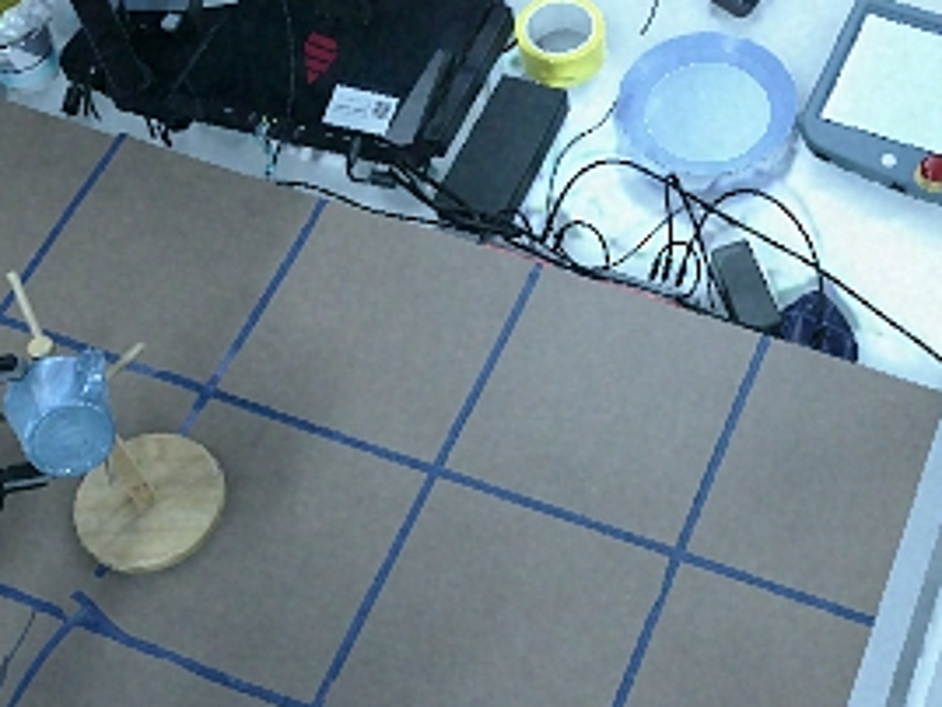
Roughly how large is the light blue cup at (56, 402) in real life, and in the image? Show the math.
Actual size: about 9.2 cm
Edge pixels: (49, 357), (68, 475)
Size in the image = sqrt((68 - 49)^2 + (475 - 357)^2) = 120 px
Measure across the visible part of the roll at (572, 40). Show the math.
Actual size: about 9.7 cm
Edge pixels: (519, 40), (604, 40)
Size in the image = 604 - 519 = 85 px
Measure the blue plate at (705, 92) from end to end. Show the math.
Actual size: about 20.3 cm
Edge pixels: (617, 103), (798, 103)
Size in the image = 798 - 617 = 181 px
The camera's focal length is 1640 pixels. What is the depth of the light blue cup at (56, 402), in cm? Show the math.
Depth = focal length * actual size / size in the image = 1640 * 9.2 / 120 = 125.7 cm
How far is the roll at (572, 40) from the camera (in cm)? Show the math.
Depth = focal length * actual size / size in the image = 1640 * 9.7 / 85 = 187.2 cm
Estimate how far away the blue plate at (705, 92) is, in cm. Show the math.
Depth = focal length * actual size / size in the image = 1640 * 20.3 / 181 = 183.9 cm
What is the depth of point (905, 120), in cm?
179.1
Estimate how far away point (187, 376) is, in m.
1.581
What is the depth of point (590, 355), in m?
1.589
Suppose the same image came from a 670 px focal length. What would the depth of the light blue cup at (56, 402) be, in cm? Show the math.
Depth = focal length * actual size / size in the image = 670 * 9.2 / 120 = 51.4 cm
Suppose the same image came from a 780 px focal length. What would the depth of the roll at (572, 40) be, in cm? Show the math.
Depth = focal length * actual size / size in the image = 780 * 9.7 / 85 = 89.0 cm
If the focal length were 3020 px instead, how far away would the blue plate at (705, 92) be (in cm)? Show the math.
Depth = focal length * actual size / size in the image = 3020 * 20.3 / 181 = 338.7 cm
